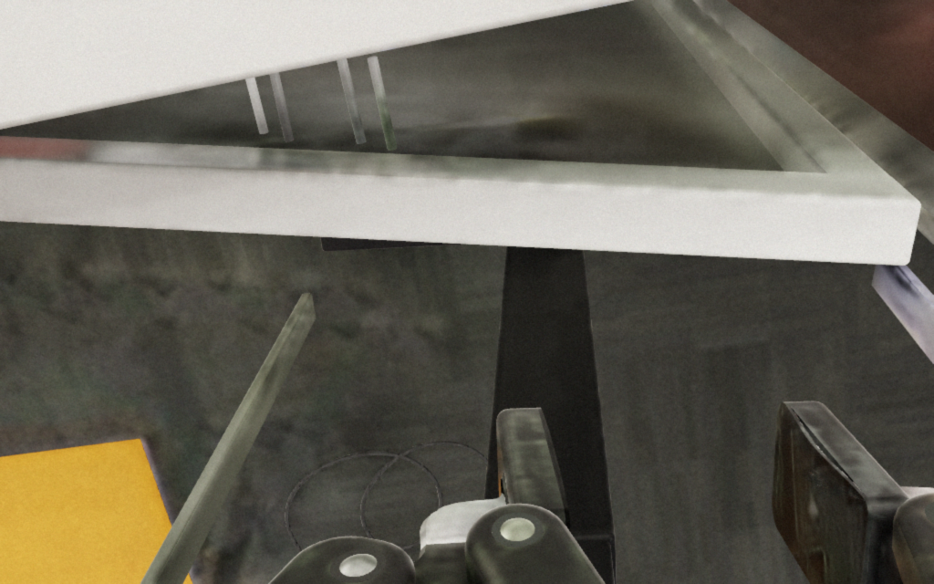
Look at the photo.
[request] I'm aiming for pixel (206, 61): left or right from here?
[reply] Left.
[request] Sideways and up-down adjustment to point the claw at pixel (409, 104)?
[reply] Left 5.2 cm, up 2.9 cm.
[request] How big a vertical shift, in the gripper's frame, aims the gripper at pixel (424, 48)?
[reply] Up 4.7 cm.
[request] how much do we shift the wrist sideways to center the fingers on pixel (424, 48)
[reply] Left 4.9 cm.
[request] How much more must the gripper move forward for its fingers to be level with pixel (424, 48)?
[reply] ~44.0 cm.
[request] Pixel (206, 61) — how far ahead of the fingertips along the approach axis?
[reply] ~7.2 cm.
